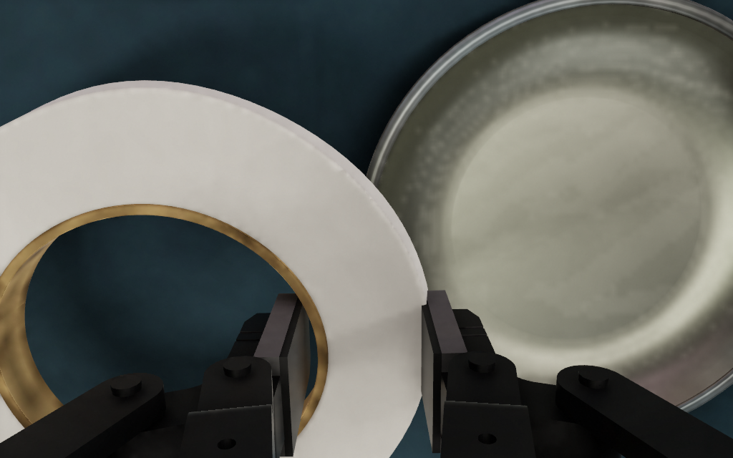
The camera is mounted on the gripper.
<question>Tell me the distance from the viewpoint to point (x=84, y=30). [centimeters] Tell me briefly.</question>
<answer>Somewhere near 18.5 centimetres.</answer>
<question>Give me the direct distance from point (x=558, y=395) to point (x=300, y=122). [centimeters] Tell me briefly.</question>
<answer>Roughly 11.6 centimetres in a straight line.</answer>
<question>How far back from the lens is point (x=558, y=395) (centimeters)? Tell me briefly.</question>
<answer>It's about 10.9 centimetres away.</answer>
<question>does the camera sit more than 49 centimetres from point (x=527, y=201)
(yes/no)</question>
<answer>No</answer>
<question>Now find how far point (x=527, y=201) is from point (x=588, y=235). [centimeters] Tell me briefly.</question>
<answer>Around 2.3 centimetres, point to point.</answer>
<question>Estimate how far point (x=492, y=172) lies from point (x=650, y=268) in the physical scene. [centimeters] Tell me briefly.</question>
<answer>roughly 6.0 centimetres</answer>
<question>What distance is point (x=492, y=172) from the camera at (centimeters)? Tell me briefly.</question>
<answer>Maybe 19.5 centimetres.</answer>
